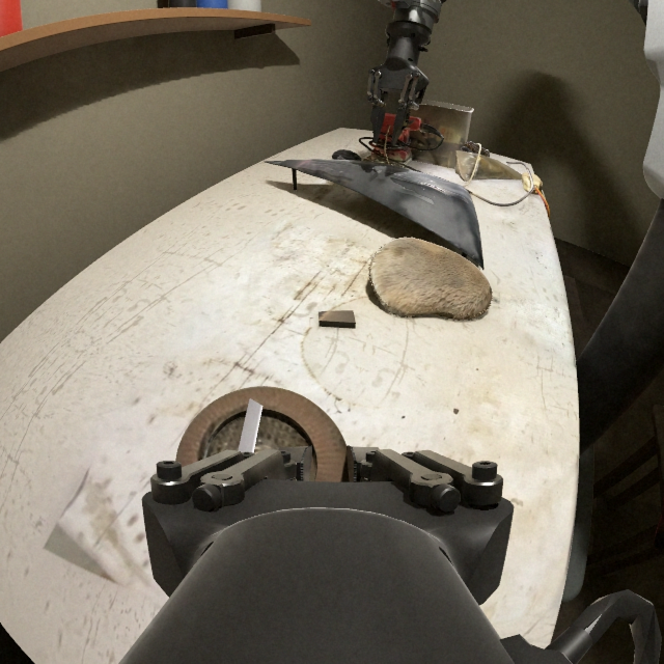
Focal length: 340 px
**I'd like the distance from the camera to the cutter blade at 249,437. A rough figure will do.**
18 cm.

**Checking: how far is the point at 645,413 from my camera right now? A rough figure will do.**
111 cm.

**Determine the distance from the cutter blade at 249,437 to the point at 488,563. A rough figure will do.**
15 cm.

